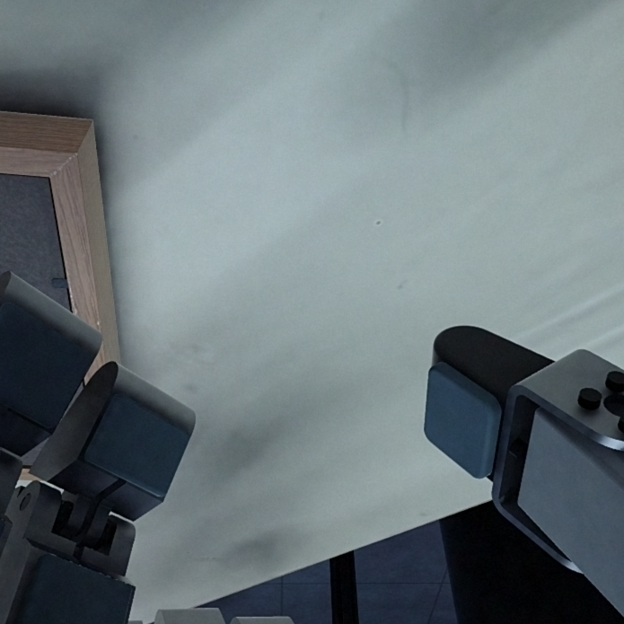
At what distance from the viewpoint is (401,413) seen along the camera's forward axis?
0.32m

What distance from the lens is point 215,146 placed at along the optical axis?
0.737ft

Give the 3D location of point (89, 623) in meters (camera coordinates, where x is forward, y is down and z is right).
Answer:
(0.134, 0.062, -0.044)

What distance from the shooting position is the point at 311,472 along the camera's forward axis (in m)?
0.35

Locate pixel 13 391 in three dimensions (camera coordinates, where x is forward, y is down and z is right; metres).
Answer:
(0.134, 0.016, -0.060)

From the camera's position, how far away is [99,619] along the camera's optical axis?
0.14 m

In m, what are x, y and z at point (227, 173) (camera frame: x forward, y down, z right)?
(0.232, -0.048, -0.029)

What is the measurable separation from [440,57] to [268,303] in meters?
0.12

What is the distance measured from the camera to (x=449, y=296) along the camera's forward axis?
0.27 metres

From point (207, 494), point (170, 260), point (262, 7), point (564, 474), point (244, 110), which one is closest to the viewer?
point (564, 474)

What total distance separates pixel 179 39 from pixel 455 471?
0.26 metres

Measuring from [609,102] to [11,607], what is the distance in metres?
0.22

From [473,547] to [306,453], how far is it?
30.6 cm

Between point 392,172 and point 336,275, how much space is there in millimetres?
49

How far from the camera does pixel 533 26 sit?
20.0 cm

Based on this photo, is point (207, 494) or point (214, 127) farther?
point (207, 494)

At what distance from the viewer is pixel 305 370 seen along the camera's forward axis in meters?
0.30

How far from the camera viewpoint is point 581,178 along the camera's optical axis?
0.775ft

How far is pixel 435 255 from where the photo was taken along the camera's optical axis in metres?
0.26

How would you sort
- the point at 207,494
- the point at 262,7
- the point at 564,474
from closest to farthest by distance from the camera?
the point at 564,474, the point at 262,7, the point at 207,494

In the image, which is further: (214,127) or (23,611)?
(214,127)

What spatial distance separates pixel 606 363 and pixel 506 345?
21 millimetres
